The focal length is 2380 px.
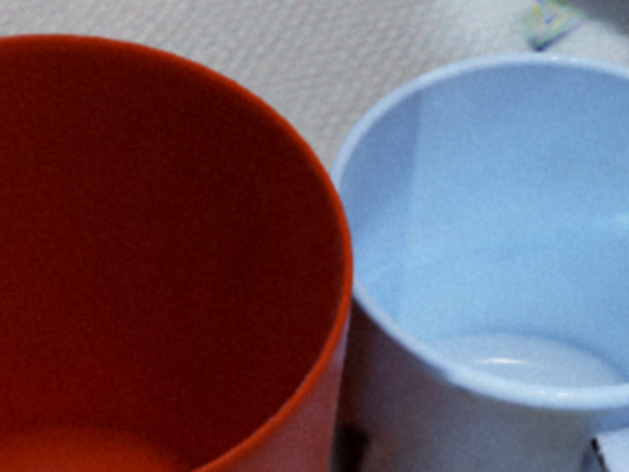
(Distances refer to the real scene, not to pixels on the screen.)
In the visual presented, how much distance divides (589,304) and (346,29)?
11.2 centimetres

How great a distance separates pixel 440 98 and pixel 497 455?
0.071 metres

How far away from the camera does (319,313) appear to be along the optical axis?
15.11 inches

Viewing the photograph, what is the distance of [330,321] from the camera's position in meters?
0.373

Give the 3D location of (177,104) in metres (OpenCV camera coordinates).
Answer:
(-0.023, -0.022, 0.391)

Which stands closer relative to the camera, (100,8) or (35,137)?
(35,137)

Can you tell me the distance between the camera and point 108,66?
0.390m

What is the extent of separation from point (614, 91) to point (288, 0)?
146 mm

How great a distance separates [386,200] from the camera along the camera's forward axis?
0.435 metres

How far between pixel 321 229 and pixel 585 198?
9.0cm

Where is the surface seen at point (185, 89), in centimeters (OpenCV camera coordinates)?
(-2.1, -2.4, 38.8)

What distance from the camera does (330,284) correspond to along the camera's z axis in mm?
372

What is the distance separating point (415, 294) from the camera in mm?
464

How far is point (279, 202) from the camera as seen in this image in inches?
15.24

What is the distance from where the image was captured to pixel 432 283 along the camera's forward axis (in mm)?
465

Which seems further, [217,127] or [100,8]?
[100,8]

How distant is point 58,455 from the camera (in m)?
0.460

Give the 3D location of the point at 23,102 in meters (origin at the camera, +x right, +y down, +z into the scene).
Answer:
(-0.049, -0.022, 0.396)

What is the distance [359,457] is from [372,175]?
0.166 ft
